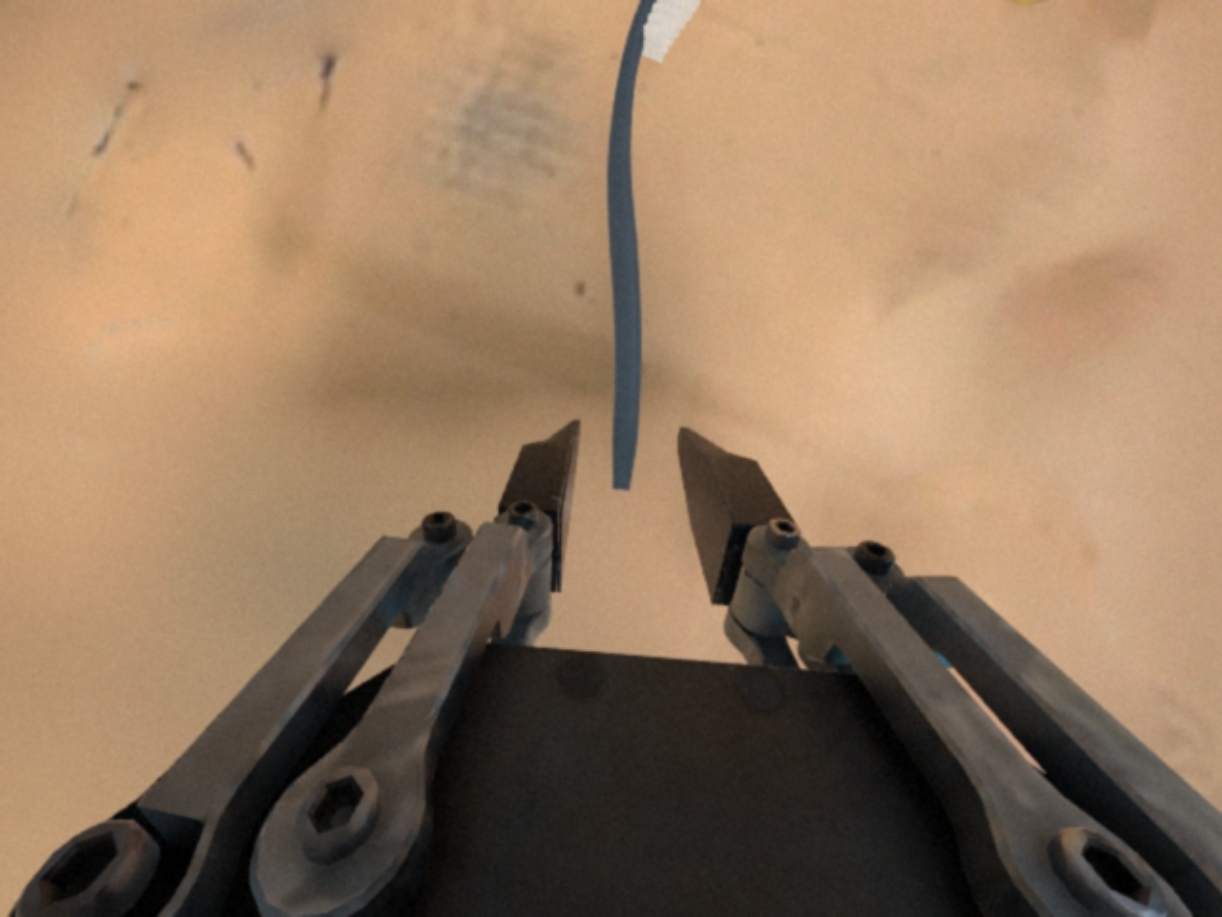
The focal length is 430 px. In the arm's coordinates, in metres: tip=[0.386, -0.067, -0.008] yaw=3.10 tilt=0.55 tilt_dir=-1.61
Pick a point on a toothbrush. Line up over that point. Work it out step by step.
Toothbrush: pixel (625, 281)
Spot straight below the gripper: (627, 433)
Error right in the picture ≈ -0.005 m
Error up in the picture ≈ 0.046 m
Picture right, in the arm's axes = (cos(yaw), sin(yaw)) = (cos(3.10), sin(3.10)) = (-0.999, 0.042)
Picture up, in the arm's axes = (-sin(yaw), cos(yaw)) = (-0.042, -0.999)
Move = error right × picture right + error up × picture up = -0.005 × (-0.999, 0.042) + 0.046 × (-0.042, -0.999) = (0.003, -0.046) m
New position = tip + move = (0.386, -0.067) + (0.003, -0.046) = (0.389, -0.113) m
Distance to move = √(0.003² + (-0.046)²) = 0.046 m
Lined up to begin with (within 0.02 m)? 0.046 ≥ 0.02, so no
